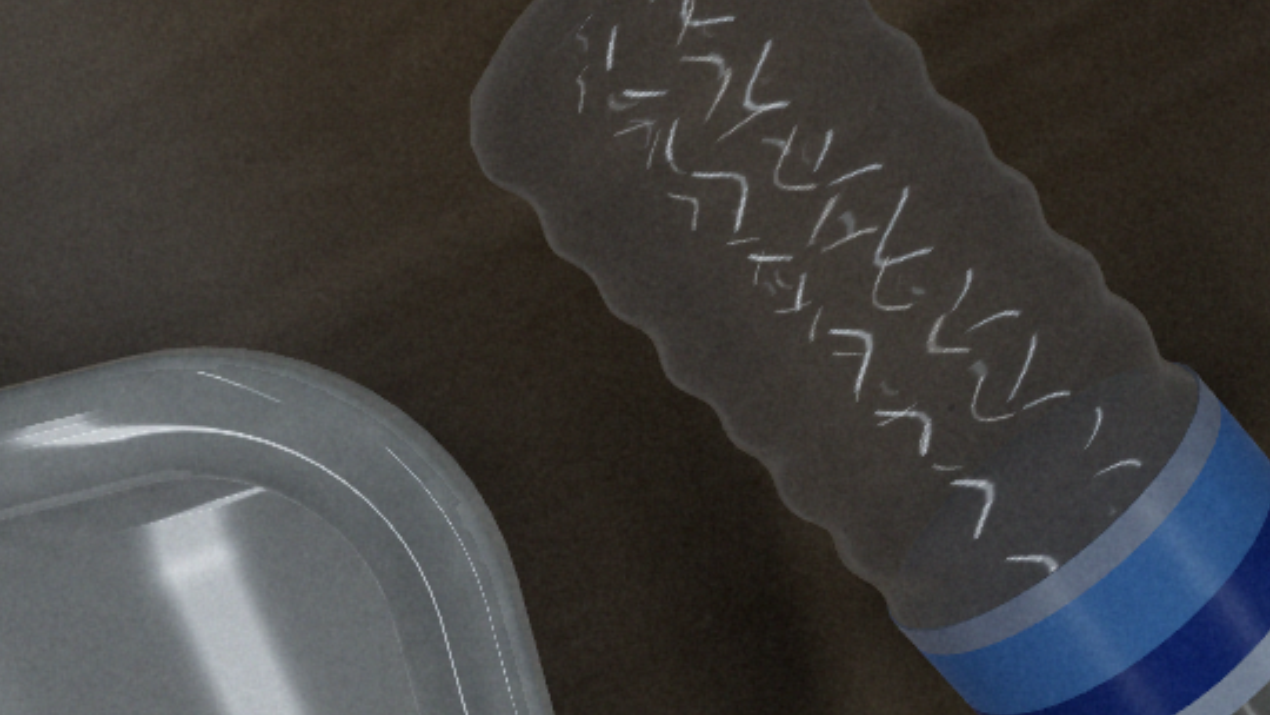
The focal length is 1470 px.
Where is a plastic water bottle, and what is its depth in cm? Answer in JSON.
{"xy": [803, 170], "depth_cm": 19.7}
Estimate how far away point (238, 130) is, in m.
0.254
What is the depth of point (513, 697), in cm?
16.8
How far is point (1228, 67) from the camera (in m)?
0.259
